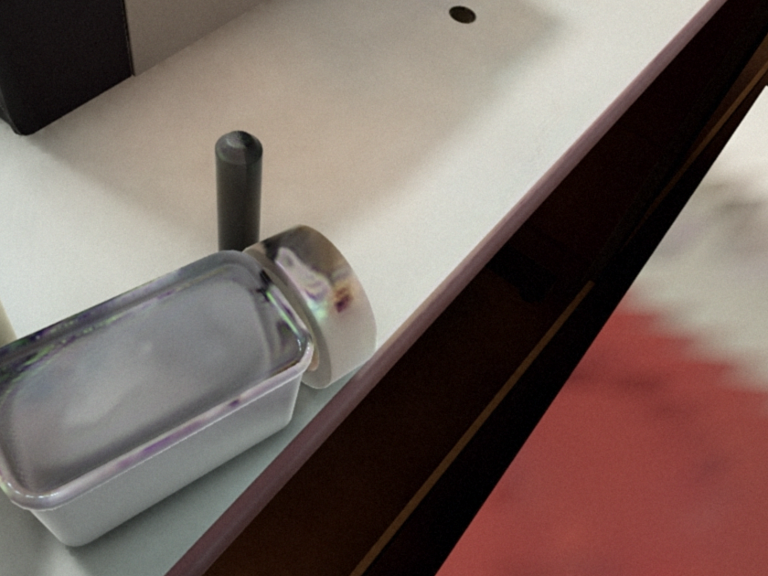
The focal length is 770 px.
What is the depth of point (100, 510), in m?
0.274
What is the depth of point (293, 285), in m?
0.301
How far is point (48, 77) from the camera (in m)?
0.392
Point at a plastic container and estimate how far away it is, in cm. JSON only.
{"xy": [123, 442], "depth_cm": 25.9}
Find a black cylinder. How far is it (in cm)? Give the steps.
Location: (247, 166)
Edges: (216, 191), (261, 191)
Size in pixels = 261 − 216 = 45 px
True size ≈ 1.9 cm
Distance from the camera = focal length × true size / size in pixels = 770 × 1.9 / 45 = 32.5 cm
